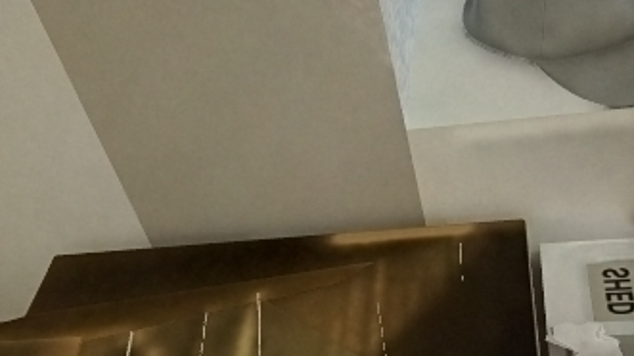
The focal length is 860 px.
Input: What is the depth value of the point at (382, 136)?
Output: 78.8 cm
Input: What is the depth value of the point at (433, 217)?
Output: 84.7 cm
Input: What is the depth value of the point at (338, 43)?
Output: 72.7 cm
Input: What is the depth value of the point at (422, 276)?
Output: 78.5 cm
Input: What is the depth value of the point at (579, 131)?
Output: 75.4 cm
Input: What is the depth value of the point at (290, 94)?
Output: 77.1 cm
